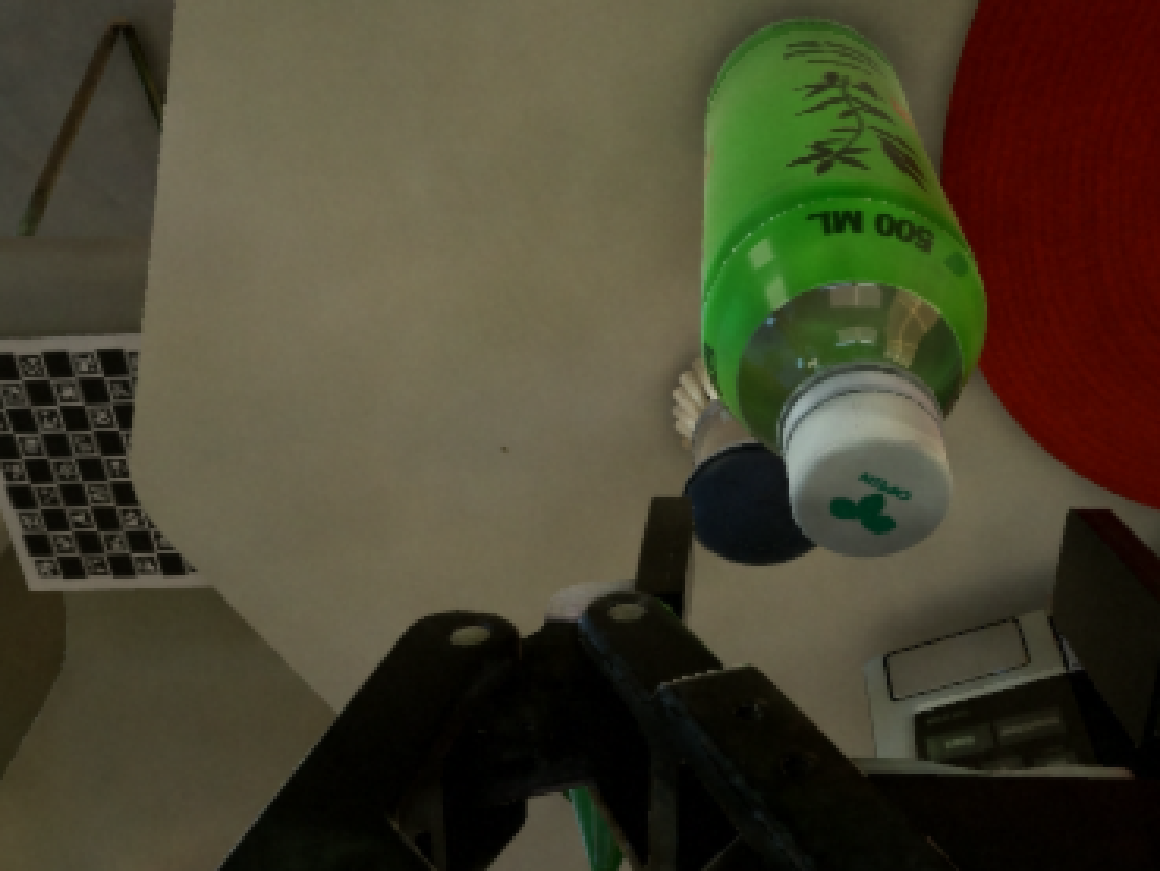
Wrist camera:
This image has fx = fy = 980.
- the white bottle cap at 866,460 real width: 3 cm.
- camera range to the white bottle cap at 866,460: 17 cm.
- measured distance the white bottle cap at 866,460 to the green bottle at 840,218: 6 cm.
